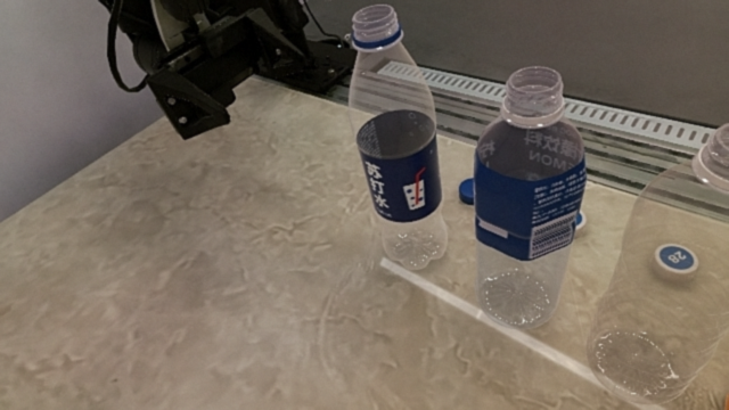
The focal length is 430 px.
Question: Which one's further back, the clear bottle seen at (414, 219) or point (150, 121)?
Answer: Point (150, 121)

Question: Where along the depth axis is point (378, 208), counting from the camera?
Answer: 35.0 cm

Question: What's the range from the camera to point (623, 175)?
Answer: 42.9 cm

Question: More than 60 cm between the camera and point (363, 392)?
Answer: No

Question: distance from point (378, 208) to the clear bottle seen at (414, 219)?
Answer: 3.0 cm

